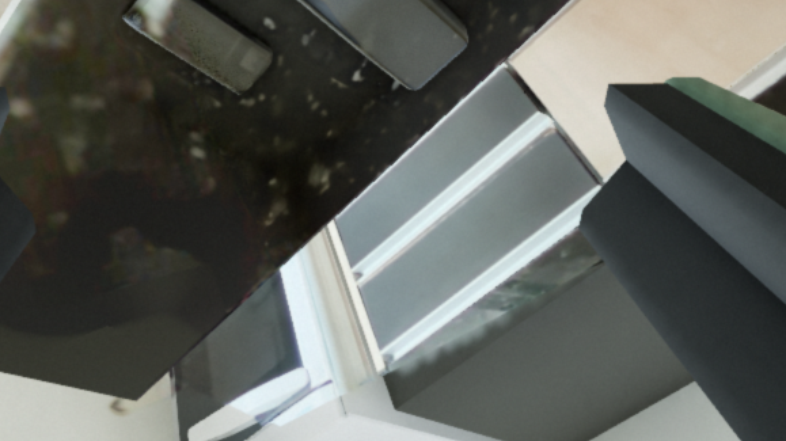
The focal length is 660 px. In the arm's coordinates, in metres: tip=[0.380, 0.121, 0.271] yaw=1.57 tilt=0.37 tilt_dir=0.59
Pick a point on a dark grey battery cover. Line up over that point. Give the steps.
Dark grey battery cover: pixel (171, 26)
Where the gripper would land: above the image
Gap right in the image ≈ -0.019 m
Gap up in the image ≈ -0.113 m
Image right, in the arm's axes = (cos(yaw), sin(yaw)) = (cos(1.57), sin(1.57)) = (0.001, 1.000)
Image up, in the arm's axes = (-sin(yaw), cos(yaw)) = (-1.000, 0.001)
Move = gap right * image right + gap up * image up = -0.019 * (0.001, 1.000) + (-0.113) * (-1.000, 0.001) = (0.113, -0.019) m
Goal = tip + move = (0.380, 0.121) + (0.113, -0.019) = (0.493, 0.102) m
Length of the move = sqrt(0.113^2 + (-0.019)^2) = 0.115 m
Lined up before the move (within 0.02 m)? 0.115 >= 0.02, so no
